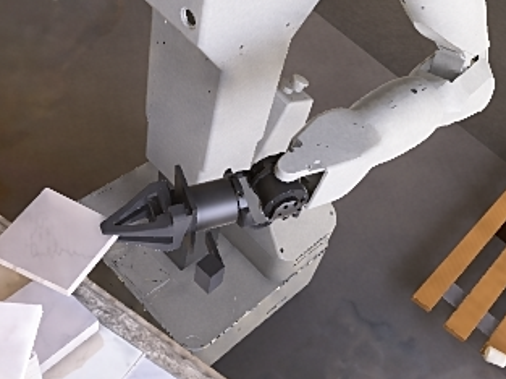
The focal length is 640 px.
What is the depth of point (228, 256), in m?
1.631
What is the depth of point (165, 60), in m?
1.112
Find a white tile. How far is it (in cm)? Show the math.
Position in the image: (47, 225)
Edge pixels: (26, 275), (84, 205)
Span in pixels = √((84 - 26)² + (275 - 205)²) = 91 px
Real span ≈ 10.0 cm
Depth = focal length × real span / span in pixels = 640 × 10.0 / 91 = 70.3 cm
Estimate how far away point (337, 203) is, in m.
2.144
